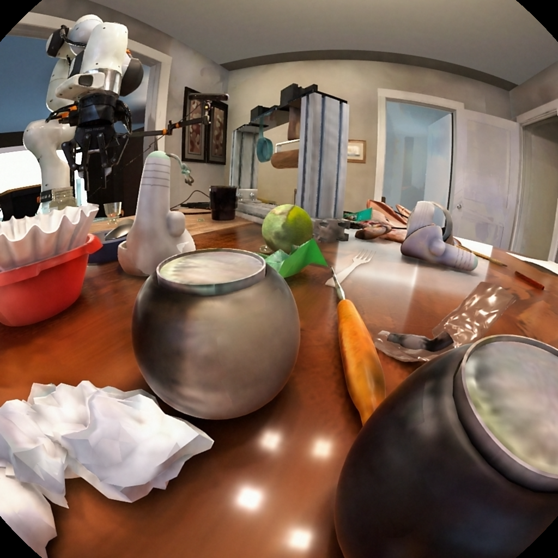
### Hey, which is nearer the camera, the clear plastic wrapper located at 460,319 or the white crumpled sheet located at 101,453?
white crumpled sheet

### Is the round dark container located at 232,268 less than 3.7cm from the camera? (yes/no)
No

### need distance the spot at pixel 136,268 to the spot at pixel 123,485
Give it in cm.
22.0

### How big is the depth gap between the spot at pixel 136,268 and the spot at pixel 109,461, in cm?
18.3

